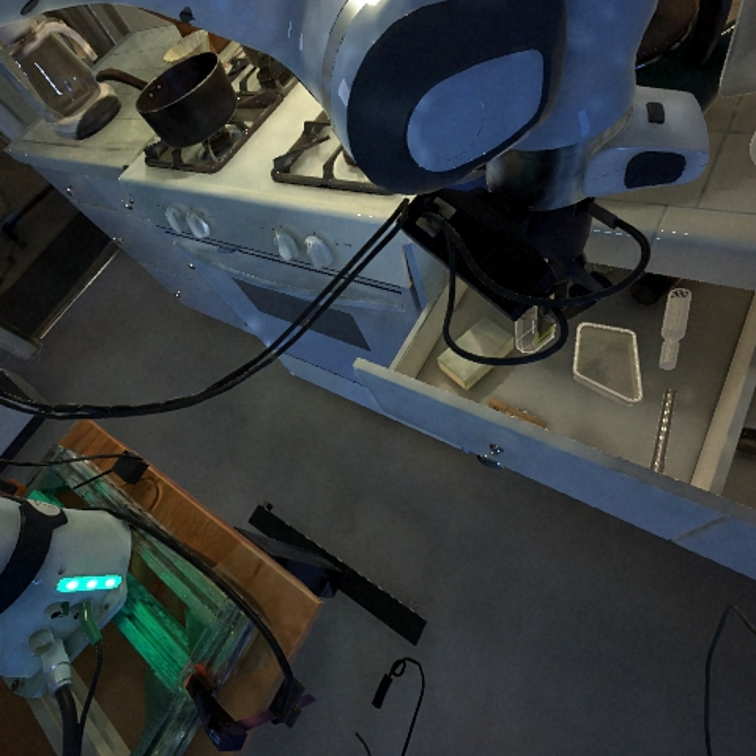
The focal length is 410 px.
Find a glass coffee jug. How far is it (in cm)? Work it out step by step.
Location: (41, 65)
Opposite edges: (36, 92), (86, 44)
Apparent span = sqrt((86 - 36)^2 + (92 - 44)^2) = 69 px
Actual span: about 18.0 cm
Depth = focal length * actual span / apparent span = 410 * 18.0 / 69 = 107.0 cm
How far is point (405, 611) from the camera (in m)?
1.127
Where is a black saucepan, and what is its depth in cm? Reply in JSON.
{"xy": [189, 115], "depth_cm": 75.0}
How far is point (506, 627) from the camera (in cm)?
106.6
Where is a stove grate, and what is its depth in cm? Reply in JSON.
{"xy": [271, 104], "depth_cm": 82.6}
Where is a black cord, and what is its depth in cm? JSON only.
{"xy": [222, 585], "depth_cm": 46.7}
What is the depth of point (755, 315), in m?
0.474
